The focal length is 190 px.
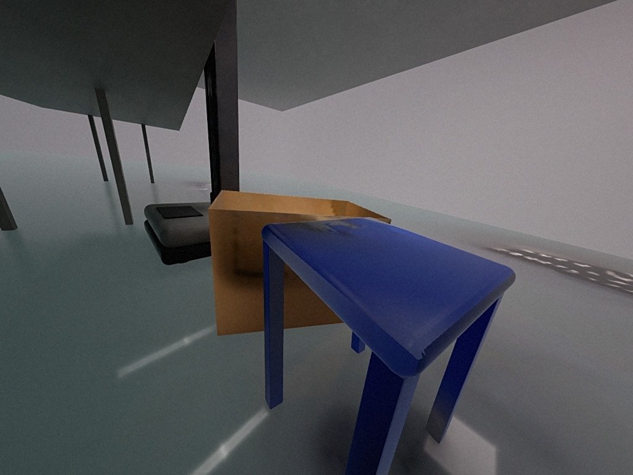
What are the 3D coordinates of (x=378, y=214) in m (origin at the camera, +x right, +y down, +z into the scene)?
(0.191, -0.070, 0.600)

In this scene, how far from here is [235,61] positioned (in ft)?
2.823

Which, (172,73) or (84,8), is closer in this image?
(84,8)

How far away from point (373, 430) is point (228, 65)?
1.220 meters

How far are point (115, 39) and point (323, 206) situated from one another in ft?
2.304

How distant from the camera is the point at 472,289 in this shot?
207mm

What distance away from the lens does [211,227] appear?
44.1cm

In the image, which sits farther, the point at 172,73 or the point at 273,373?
the point at 172,73

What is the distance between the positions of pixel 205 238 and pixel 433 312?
0.885 m

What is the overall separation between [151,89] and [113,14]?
640 mm

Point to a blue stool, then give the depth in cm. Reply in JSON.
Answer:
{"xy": [404, 293], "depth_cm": 18.5}

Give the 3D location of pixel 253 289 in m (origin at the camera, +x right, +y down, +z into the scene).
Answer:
(-0.172, 0.141, 0.525)

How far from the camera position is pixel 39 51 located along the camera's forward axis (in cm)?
61.0

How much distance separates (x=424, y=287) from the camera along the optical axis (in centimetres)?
20.0

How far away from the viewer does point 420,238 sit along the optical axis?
1.188 feet

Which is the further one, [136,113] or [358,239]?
[136,113]

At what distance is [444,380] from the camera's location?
1.172ft

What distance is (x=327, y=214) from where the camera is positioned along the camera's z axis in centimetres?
78.4
